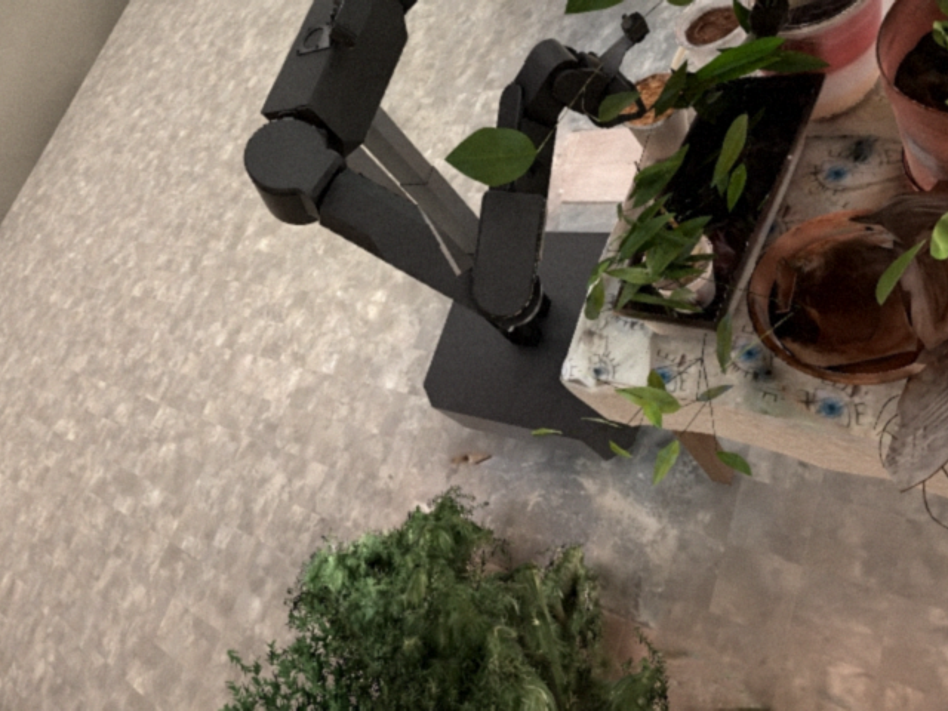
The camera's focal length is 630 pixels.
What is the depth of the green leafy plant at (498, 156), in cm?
78.5
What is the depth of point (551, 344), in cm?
175.2
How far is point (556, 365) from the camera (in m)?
1.719
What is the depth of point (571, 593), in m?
1.562
